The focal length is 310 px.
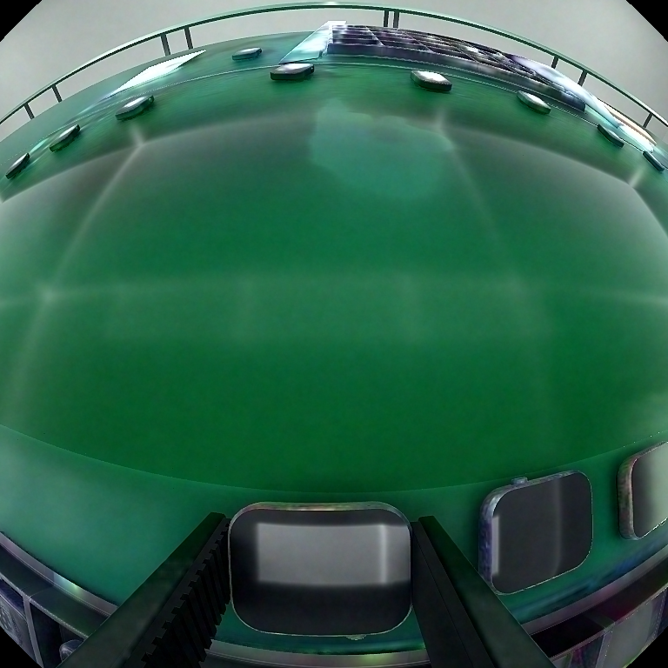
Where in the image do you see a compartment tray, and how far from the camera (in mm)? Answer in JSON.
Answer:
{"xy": [442, 52], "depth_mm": 330}

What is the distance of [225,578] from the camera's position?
0.056 m

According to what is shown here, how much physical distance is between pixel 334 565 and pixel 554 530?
0.247 ft

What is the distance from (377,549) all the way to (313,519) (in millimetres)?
18

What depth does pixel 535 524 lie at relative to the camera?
0.071m

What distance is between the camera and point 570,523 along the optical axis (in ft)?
0.227

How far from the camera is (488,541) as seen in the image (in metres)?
0.071

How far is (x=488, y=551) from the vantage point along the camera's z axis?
69 millimetres

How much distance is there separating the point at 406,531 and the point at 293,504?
30 millimetres

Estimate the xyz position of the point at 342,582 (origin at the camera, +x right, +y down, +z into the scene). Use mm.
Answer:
(2, 61, 58)

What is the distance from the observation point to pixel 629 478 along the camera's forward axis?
7.3 cm

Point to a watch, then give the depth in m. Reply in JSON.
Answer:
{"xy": [284, 557], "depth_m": 0.061}

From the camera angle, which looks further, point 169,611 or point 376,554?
point 376,554

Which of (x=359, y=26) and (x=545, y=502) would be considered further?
(x=359, y=26)

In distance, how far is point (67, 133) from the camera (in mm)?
231

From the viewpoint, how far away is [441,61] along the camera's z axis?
306 mm

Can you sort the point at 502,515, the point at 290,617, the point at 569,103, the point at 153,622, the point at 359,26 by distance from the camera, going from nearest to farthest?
the point at 153,622 < the point at 290,617 < the point at 502,515 < the point at 569,103 < the point at 359,26

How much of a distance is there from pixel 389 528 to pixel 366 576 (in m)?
0.014

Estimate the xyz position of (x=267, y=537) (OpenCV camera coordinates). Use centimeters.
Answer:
(-1.7, 5.1, 6.3)
